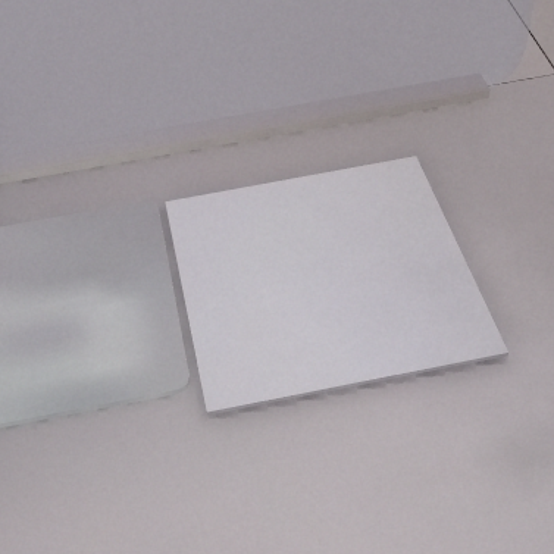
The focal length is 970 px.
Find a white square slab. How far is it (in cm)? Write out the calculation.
Pixel: (260, 260)
Edge pixels: (186, 308), (461, 254)
Size in the image = √((461 - 186)² + (308 - 254)²) = 280 px
Actual size ≈ 8.7 cm
Distance = focal length × actual size / size in the image = 970 × 8.7 / 280 = 30.1 cm
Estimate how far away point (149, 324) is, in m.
0.29
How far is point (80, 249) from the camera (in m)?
0.32
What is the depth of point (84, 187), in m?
0.34
